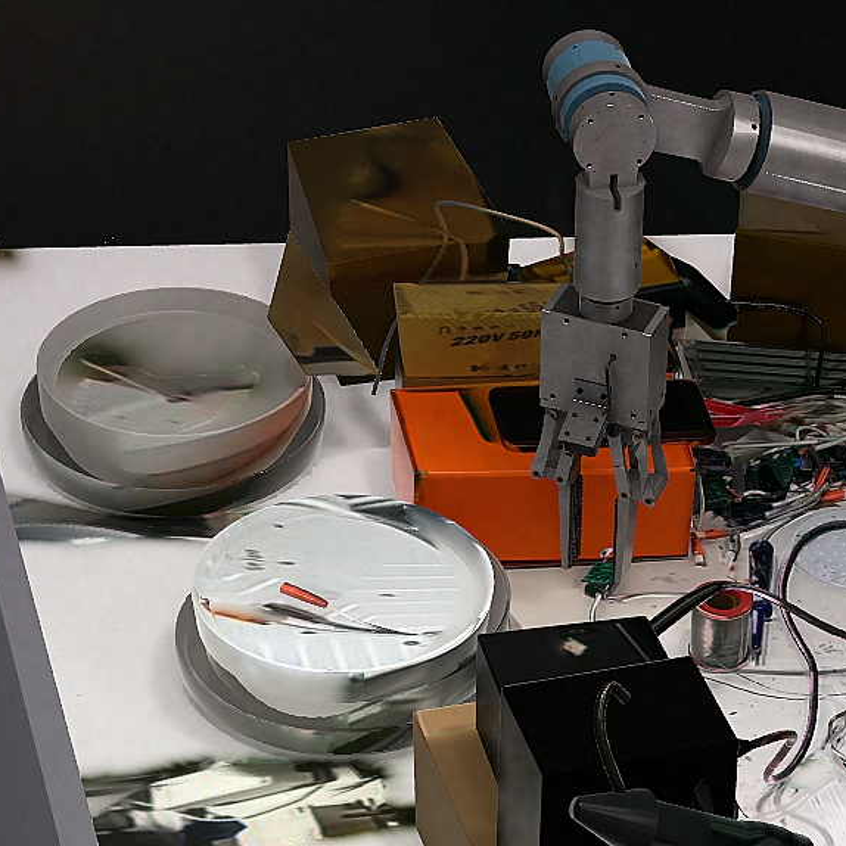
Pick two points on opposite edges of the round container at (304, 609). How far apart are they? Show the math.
Real size ≈ 21.5 cm
Endpoints: (202, 642), (486, 553)
Size in the image = √((486 − 202)² + (642 − 553)²) = 298 px
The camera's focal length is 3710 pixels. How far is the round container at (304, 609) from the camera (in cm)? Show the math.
Distance from the camera = focal length × real size / size in the image = 3710 × 21.5 / 298 = 267.7 cm
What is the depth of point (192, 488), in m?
2.771
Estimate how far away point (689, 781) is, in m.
2.234
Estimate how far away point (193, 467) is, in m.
2.782
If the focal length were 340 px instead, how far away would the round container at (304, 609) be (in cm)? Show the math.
Distance from the camera = focal length × real size / size in the image = 340 × 21.5 / 298 = 24.5 cm
